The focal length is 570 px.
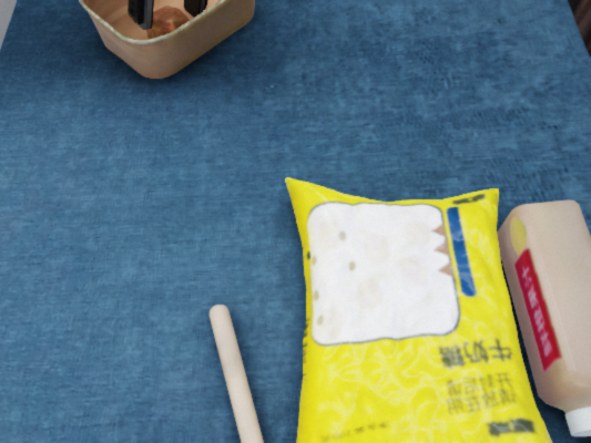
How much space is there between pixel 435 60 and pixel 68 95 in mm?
362

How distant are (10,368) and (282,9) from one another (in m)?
0.431

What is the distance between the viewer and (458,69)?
57.1cm

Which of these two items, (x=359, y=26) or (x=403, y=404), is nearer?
(x=403, y=404)

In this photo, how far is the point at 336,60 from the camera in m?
0.573

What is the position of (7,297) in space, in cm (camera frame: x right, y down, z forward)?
(-22.1, 5.8, 44.1)

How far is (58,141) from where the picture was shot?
51.5 cm

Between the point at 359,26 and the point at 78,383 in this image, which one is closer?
the point at 78,383

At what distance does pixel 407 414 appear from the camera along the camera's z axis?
14.07 inches

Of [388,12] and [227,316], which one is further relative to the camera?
[388,12]

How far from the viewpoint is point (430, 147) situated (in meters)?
0.521

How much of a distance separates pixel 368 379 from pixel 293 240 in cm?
13.8

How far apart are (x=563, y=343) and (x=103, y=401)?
31.9cm

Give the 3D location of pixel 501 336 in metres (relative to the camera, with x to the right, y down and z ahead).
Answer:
(0.139, 0.077, 0.379)

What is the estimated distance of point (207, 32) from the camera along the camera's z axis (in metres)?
0.553

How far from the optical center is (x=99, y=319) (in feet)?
1.421

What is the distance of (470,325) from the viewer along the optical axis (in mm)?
376
